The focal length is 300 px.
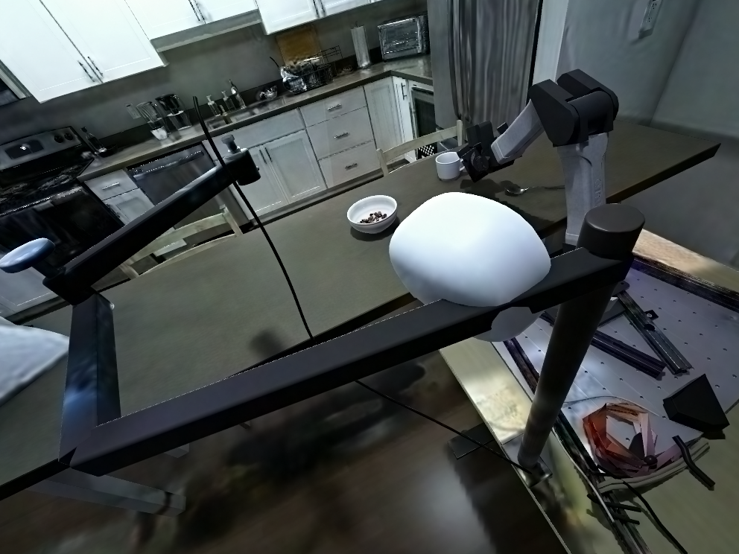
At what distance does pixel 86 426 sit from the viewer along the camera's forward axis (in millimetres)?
186

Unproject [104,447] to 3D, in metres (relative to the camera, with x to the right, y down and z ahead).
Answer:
(-0.147, 0.097, 0.171)

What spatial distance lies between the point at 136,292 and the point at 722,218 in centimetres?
261.8

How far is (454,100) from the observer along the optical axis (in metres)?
1.725

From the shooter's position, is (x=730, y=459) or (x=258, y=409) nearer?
(x=258, y=409)

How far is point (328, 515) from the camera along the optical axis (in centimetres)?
120.6

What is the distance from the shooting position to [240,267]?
1.028 meters

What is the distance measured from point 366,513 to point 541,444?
1.104 metres

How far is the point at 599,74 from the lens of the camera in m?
1.276

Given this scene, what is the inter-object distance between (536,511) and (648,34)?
1996 millimetres

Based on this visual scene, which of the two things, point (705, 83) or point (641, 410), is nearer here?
point (641, 410)

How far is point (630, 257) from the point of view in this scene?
0.169 meters

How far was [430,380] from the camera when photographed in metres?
1.516

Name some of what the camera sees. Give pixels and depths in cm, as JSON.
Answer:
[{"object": "white rounded casing", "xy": [433, 250], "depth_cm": 18.3}]

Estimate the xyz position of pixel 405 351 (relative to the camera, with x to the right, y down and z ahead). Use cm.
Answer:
(2.3, 4.6, 17.4)

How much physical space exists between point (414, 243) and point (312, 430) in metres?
1.550

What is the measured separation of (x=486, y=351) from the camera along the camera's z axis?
66.2 cm

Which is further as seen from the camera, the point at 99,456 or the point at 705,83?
the point at 705,83
